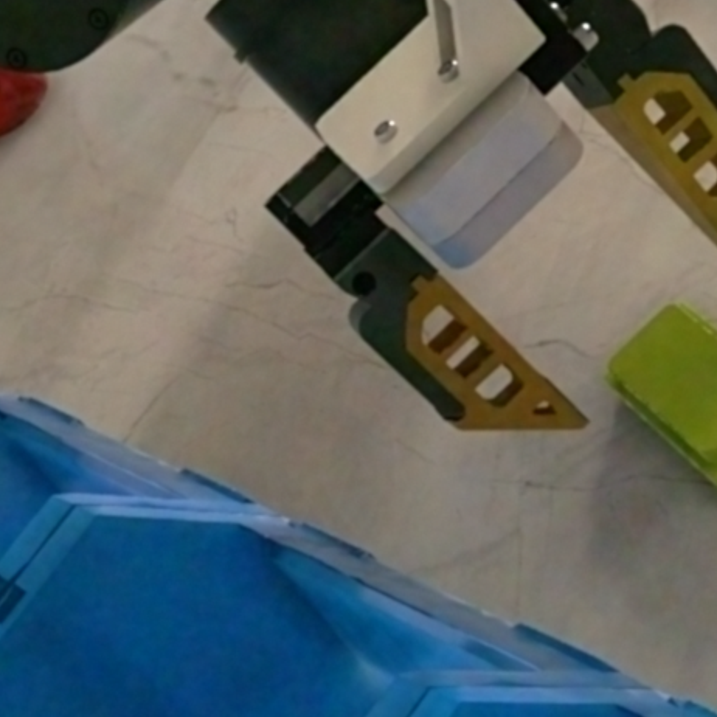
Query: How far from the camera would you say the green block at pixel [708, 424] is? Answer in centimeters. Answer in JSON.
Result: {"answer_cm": 70.6}
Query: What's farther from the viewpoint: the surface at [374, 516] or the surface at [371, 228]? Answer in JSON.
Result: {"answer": "surface at [374, 516]"}
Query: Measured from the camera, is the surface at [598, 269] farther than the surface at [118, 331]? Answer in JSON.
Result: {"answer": false}
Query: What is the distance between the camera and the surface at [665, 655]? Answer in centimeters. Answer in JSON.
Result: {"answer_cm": 68.4}
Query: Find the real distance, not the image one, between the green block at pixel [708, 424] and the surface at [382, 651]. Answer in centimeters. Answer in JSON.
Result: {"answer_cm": 10.5}
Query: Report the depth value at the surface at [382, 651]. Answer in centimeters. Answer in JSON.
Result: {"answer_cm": 69.6}
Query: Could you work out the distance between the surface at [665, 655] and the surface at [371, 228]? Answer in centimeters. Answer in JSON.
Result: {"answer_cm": 13.3}
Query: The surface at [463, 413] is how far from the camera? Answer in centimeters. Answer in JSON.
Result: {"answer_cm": 67.3}
